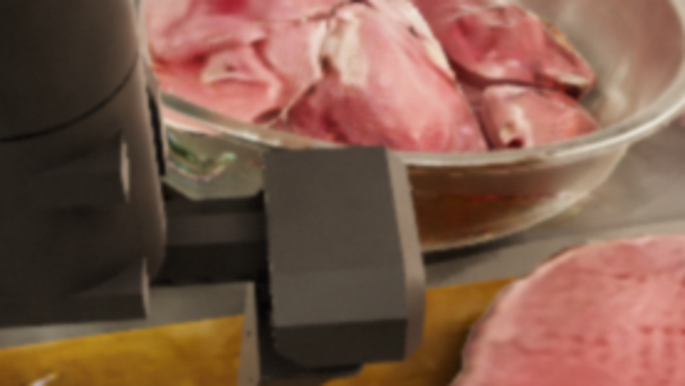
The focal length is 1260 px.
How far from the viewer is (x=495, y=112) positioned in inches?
24.84

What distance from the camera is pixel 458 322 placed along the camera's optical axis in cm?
53.2

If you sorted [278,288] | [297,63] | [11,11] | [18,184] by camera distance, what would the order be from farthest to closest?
[297,63] → [278,288] → [18,184] → [11,11]

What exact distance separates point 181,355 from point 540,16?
13.44 inches

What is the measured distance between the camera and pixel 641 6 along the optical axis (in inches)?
26.23

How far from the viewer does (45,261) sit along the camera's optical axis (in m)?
0.289

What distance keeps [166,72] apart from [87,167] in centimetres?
26.5

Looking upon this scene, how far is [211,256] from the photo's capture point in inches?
12.91

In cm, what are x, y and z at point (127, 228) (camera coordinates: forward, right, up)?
(29.8, -5.0, -0.9)

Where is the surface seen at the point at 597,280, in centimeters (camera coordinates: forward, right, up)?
(49.7, 10.2, -3.5)

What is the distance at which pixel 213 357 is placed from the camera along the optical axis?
1.638ft

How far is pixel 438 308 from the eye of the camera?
0.539m

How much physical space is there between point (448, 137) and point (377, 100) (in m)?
0.044

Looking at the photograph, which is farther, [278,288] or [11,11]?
[278,288]

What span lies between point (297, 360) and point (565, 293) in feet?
0.649

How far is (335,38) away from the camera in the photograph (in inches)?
21.53

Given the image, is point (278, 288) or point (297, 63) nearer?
point (278, 288)
